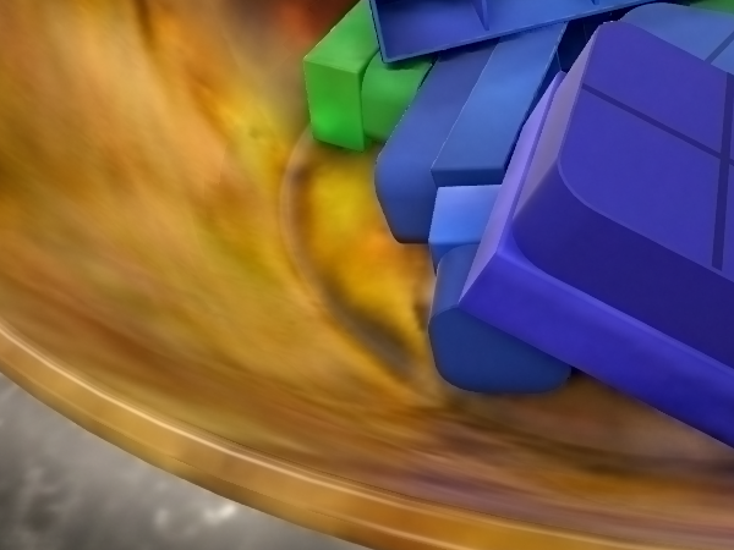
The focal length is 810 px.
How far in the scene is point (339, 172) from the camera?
0.25 m

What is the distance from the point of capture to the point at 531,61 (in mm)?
217

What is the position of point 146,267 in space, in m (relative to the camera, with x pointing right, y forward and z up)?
(-0.047, 0.171, 0.002)

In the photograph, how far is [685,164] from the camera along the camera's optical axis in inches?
5.73

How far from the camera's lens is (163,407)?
0.09m

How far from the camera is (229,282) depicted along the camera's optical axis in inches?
7.59

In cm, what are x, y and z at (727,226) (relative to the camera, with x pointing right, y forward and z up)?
(6.2, 13.9, 0.8)

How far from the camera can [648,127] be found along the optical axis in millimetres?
149

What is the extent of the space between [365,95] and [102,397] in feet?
0.56

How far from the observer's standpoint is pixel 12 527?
18.8cm

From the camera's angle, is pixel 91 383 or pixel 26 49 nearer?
pixel 91 383

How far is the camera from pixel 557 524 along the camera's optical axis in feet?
0.23

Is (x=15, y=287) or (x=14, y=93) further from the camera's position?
(x=14, y=93)

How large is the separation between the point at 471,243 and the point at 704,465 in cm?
6.2

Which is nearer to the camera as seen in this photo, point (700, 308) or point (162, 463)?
point (162, 463)

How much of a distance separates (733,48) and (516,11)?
64mm

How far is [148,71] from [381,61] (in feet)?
0.23
